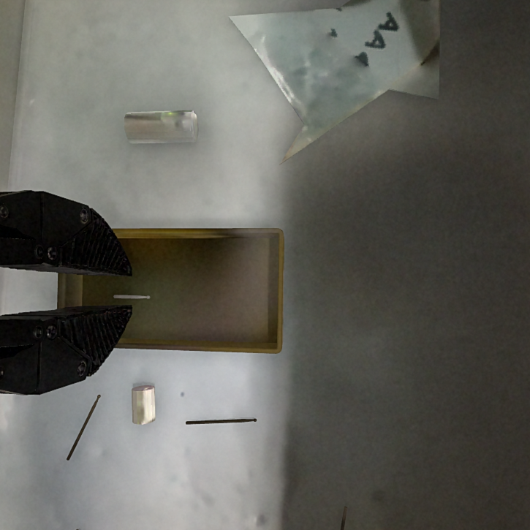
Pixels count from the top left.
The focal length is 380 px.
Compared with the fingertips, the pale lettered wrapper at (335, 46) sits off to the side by 12 cm right.
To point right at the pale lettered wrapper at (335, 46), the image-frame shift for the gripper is up.
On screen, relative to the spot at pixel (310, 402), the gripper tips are higher.
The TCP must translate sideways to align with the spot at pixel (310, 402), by 10 cm right.
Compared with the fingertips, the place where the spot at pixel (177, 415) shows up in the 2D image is lower.
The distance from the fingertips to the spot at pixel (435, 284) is 18 cm.
